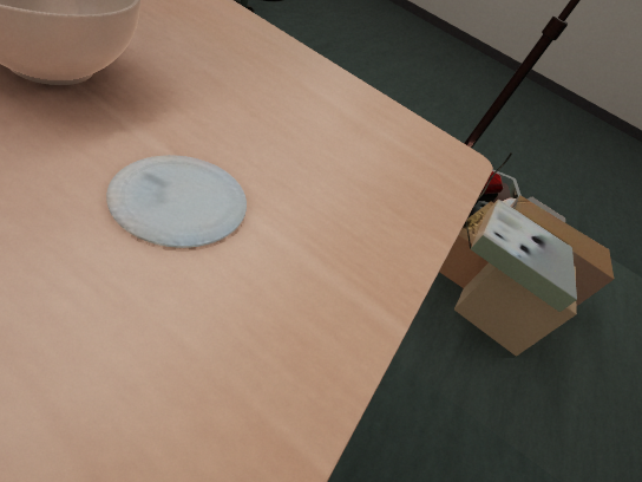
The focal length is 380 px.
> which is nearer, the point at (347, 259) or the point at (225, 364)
The point at (225, 364).
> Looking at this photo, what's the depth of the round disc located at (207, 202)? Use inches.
9.5 in.
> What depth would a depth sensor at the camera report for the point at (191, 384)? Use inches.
6.8 in.
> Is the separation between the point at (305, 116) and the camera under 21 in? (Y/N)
Y.
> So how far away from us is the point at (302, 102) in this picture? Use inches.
14.4 in.
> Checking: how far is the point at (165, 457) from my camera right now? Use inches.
6.0 in.
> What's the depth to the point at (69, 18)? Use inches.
8.7 in.
